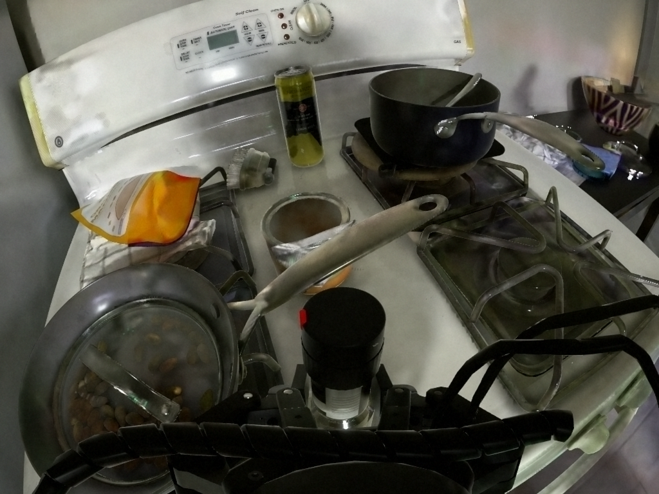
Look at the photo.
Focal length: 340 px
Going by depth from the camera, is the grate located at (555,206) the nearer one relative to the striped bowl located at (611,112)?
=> yes
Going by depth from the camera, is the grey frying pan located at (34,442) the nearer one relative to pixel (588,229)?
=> yes
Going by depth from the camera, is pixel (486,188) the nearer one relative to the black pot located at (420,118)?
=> no
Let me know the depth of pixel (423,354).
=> 0.273 metres
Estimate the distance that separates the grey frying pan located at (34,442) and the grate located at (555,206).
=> 0.551 metres
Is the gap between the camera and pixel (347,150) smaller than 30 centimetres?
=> no
